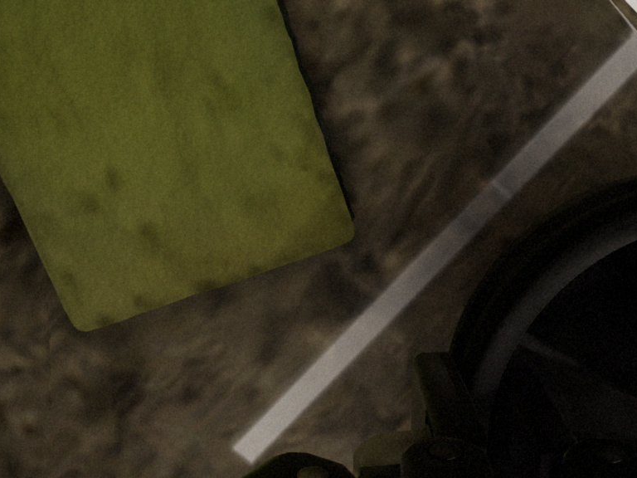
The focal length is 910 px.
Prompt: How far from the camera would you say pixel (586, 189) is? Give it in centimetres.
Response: 22.4 cm

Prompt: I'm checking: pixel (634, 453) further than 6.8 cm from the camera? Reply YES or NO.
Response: YES

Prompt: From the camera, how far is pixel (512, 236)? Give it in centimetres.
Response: 22.7 cm

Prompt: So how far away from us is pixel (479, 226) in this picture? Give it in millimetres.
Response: 226 mm

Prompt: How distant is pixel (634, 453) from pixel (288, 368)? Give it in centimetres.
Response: 12.7 cm

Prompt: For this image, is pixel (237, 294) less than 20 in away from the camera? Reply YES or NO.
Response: YES

